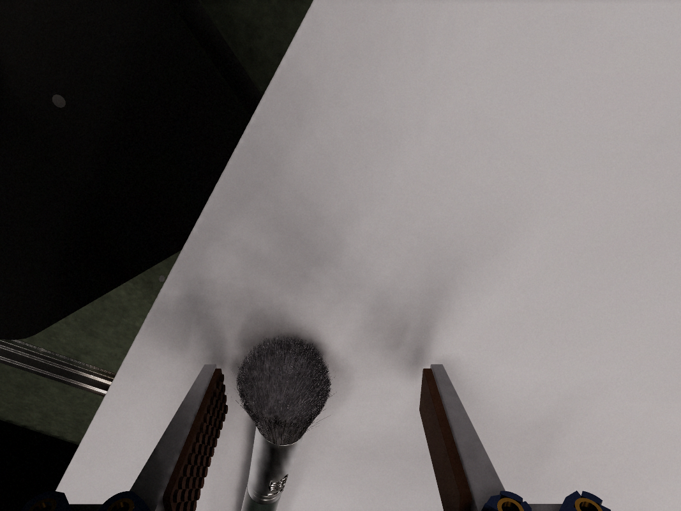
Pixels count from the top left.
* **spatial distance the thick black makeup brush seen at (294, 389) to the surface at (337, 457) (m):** 0.080
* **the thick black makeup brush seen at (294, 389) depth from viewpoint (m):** 0.150
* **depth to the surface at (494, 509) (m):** 0.102
